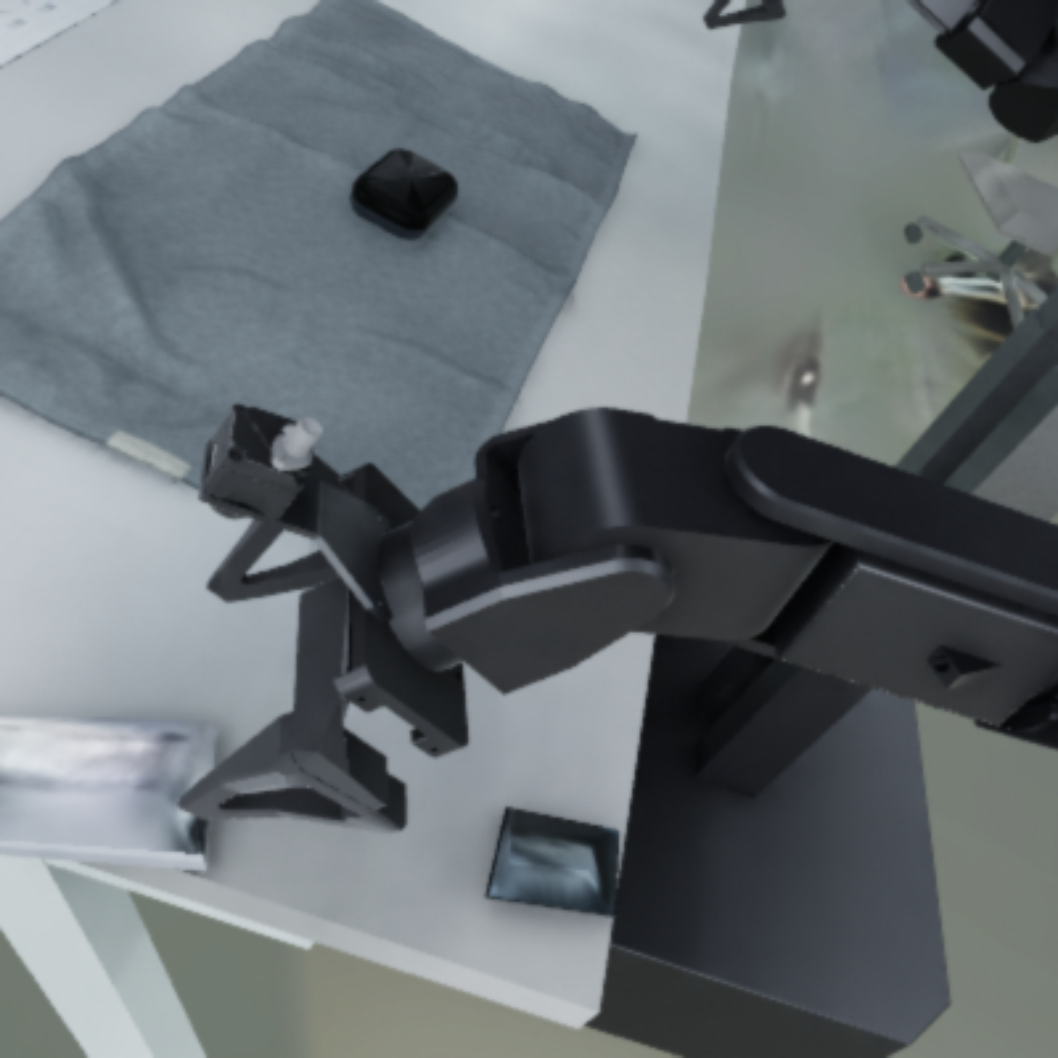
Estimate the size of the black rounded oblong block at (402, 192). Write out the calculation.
True size ≈ 6.8 cm
Endpoints: (364, 172), (444, 215)
Size in pixels = √((444 − 364)² + (215 − 172)²) = 91 px
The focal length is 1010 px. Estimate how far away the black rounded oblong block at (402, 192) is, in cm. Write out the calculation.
Distance = focal length × true size ÷ size in pixels = 1010 × 6.8 ÷ 91 = 75.5 cm
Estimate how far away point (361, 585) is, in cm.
34.4
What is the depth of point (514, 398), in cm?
72.2
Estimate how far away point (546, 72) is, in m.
1.137
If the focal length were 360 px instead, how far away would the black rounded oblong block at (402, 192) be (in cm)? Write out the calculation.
Distance = focal length × true size ÷ size in pixels = 360 × 6.8 ÷ 91 = 26.9 cm
